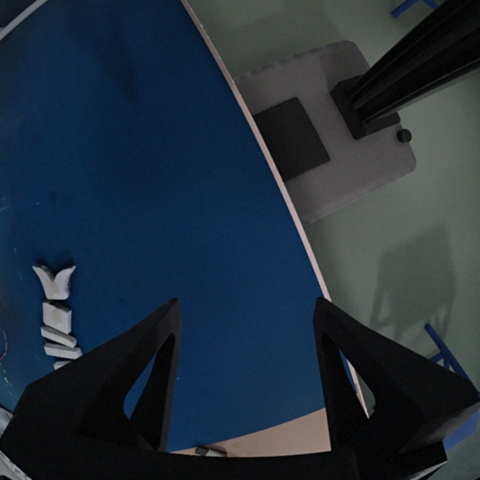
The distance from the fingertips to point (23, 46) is 0.289 metres.
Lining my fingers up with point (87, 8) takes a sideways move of 0.128 metres to the left.
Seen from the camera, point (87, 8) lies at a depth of 0.126 metres.
